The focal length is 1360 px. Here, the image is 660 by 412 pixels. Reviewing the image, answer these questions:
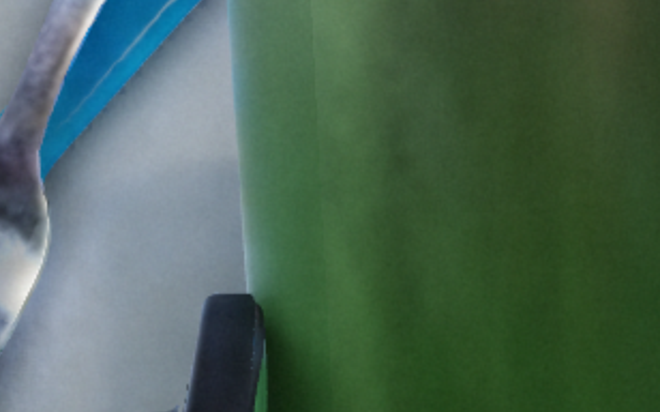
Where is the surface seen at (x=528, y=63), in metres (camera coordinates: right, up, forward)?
(0.020, 0.014, 0.136)

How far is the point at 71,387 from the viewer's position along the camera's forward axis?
0.724 feet

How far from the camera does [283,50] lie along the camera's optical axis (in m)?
0.151

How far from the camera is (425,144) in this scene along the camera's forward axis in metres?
0.138

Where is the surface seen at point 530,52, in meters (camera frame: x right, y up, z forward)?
(0.020, 0.015, 0.136)

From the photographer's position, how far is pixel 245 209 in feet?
0.529

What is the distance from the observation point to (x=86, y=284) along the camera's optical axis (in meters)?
0.226

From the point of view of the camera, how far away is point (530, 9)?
0.137 metres

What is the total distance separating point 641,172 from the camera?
13.6 centimetres

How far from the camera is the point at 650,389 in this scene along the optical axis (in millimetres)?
134

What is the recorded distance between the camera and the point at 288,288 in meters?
0.148

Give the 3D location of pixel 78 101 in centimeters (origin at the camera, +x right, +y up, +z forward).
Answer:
(-4.3, 1.8, 22.9)

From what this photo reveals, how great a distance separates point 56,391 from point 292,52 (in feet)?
0.306
